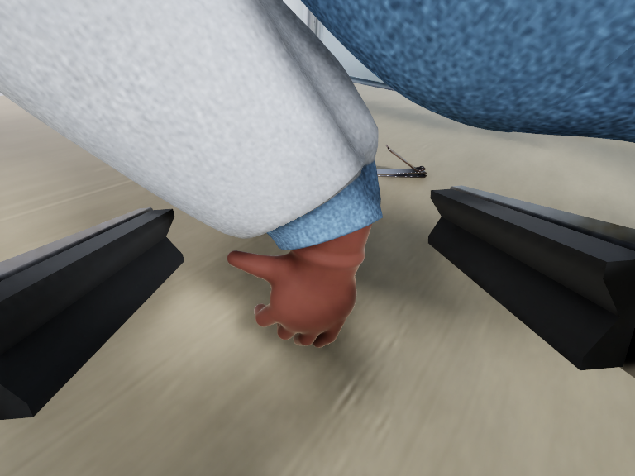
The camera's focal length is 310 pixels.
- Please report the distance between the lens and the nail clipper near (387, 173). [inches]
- 12.9in
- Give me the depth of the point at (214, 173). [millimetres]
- 76mm
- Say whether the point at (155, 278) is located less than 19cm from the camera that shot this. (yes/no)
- Yes
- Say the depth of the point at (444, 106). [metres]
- 0.068m
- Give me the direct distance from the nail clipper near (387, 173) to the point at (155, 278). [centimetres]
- 27.8cm
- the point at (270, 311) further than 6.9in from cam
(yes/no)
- No
